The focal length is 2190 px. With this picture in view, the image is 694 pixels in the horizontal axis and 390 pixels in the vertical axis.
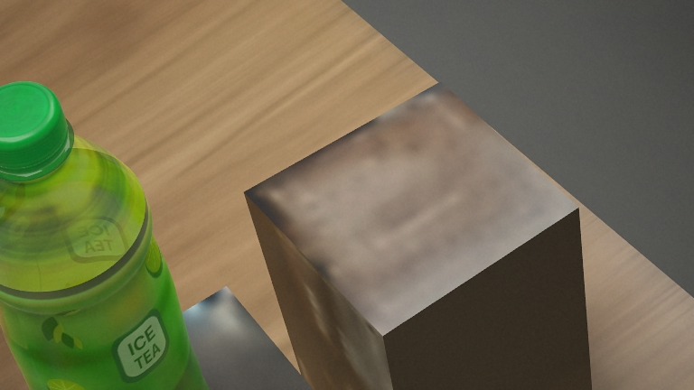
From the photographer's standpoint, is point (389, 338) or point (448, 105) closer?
point (389, 338)

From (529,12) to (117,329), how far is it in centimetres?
147.3

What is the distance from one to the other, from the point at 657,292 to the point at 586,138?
1087 millimetres

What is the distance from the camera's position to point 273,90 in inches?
44.64

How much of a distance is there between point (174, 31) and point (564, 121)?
0.99 meters

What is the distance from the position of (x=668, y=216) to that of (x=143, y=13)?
3.102 feet

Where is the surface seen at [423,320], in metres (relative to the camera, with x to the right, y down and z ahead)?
(0.030, 0.049, 0.852)

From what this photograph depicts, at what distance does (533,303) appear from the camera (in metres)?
0.89

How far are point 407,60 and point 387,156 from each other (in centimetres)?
24.1

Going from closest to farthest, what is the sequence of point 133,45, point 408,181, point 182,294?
1. point 408,181
2. point 182,294
3. point 133,45

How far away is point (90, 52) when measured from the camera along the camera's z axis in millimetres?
1169

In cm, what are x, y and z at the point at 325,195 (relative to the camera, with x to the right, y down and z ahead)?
(-0.9, 0.0, 89.2)

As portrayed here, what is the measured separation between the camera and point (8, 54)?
117.6cm

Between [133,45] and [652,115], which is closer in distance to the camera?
[133,45]

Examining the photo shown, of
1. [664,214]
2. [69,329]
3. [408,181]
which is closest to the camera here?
[69,329]

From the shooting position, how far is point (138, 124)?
3.712 feet

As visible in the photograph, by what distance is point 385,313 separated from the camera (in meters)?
0.85

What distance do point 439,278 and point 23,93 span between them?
198mm

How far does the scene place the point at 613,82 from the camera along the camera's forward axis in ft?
7.02

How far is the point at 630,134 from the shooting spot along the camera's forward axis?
2.10 meters

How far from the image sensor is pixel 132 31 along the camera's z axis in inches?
46.26

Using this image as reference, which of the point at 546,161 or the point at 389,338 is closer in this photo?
the point at 389,338

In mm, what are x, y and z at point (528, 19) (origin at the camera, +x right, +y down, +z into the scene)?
(183, -177, 2209)
